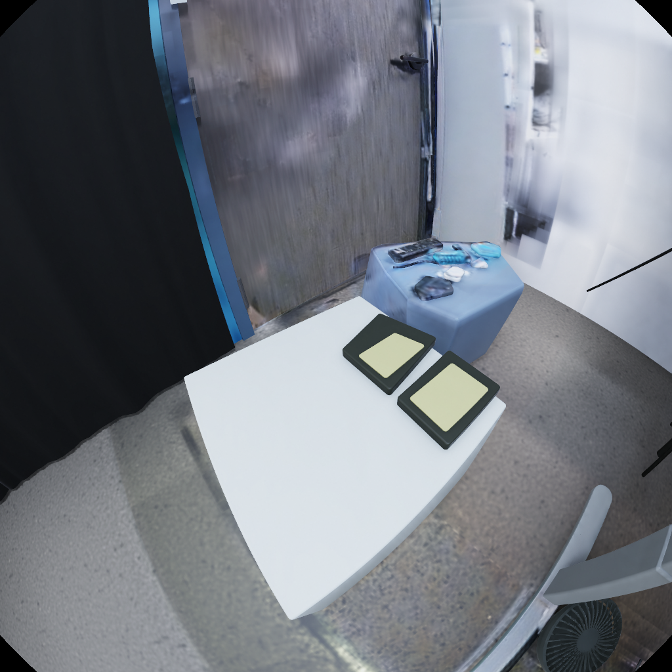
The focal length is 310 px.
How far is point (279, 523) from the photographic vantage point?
0.371 metres

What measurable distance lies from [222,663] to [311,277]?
1285 mm

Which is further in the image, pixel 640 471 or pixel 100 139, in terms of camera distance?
pixel 640 471

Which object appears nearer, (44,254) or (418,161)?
(44,254)

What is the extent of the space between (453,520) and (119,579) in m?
0.872

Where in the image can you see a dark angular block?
(440,285)

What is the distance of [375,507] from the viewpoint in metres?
0.380

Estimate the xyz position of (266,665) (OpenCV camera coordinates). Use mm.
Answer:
(-147, 694, 373)

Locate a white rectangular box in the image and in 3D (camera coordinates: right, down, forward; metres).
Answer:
(359, 383), at (0.043, 0.085, 0.546)

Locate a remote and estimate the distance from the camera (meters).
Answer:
[401,254], 0.854 meters

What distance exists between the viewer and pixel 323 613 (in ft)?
1.546

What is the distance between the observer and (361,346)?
0.586 m

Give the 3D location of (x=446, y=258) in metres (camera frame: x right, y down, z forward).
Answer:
(0.310, -0.218, 0.814)

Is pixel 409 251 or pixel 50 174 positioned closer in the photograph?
pixel 50 174

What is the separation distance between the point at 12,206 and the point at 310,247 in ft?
3.272

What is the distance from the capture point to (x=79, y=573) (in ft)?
1.540

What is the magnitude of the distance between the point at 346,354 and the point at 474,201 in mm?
1159

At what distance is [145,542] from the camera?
1.903 feet

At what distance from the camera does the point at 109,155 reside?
0.509 metres

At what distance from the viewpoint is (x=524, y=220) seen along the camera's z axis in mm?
1120
